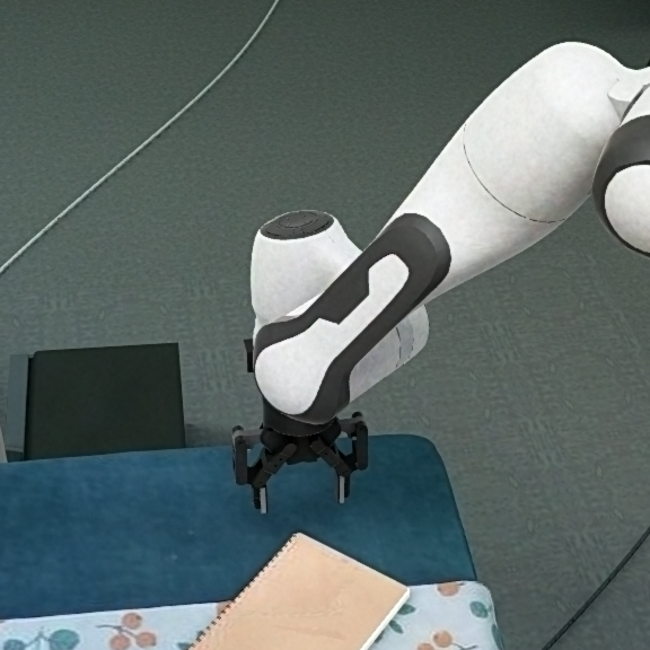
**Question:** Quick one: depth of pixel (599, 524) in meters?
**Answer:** Relative to the camera, pixel (599, 524) sits at a depth of 2.50m.

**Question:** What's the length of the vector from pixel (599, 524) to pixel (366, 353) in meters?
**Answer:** The estimated distance from pixel (366, 353) to pixel (599, 524) is 1.51m.

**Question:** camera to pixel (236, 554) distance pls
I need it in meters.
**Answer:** In this image, the depth of pixel (236, 554) is roughly 1.46m.

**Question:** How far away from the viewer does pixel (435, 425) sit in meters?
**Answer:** The camera is separated from pixel (435, 425) by 2.70m.

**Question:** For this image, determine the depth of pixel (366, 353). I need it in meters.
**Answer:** Pixel (366, 353) has a depth from the camera of 1.11m.

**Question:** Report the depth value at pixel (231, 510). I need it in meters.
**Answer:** Pixel (231, 510) sits 1.51m from the camera.

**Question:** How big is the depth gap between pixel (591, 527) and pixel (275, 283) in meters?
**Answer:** With pixel (275, 283) set to zero depth, pixel (591, 527) sits at 1.25m.

